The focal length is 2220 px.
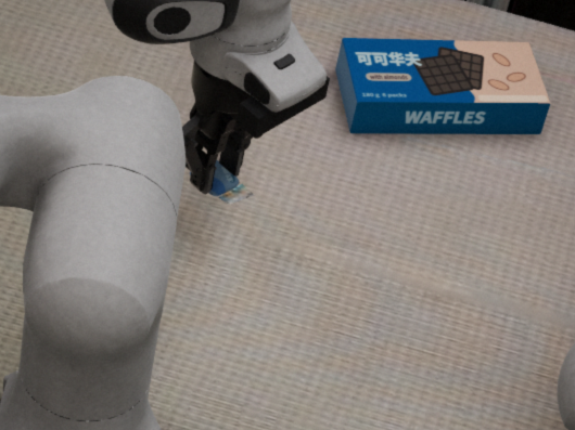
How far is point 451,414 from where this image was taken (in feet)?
6.832

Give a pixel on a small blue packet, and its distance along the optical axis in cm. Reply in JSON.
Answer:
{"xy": [222, 180], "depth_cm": 215.5}

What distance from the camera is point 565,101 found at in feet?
7.881

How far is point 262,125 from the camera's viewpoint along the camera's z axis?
1991 mm

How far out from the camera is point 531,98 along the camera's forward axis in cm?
232.7

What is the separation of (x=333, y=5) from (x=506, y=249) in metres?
0.382

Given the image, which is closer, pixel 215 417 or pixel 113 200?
pixel 113 200

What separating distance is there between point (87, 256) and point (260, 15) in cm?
41.1

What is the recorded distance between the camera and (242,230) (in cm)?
220.3

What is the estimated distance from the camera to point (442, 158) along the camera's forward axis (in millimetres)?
2314

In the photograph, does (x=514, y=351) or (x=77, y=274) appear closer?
(x=77, y=274)

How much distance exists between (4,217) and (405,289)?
39.9 cm

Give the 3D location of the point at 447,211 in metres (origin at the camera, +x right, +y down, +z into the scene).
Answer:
(0.163, -0.003, 2.262)

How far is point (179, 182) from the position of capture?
172.9 cm

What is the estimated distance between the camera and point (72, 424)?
5.981ft

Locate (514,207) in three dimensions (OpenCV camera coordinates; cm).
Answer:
(23.4, -0.8, 228.1)

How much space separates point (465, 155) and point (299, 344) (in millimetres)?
330

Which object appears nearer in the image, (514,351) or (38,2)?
(514,351)
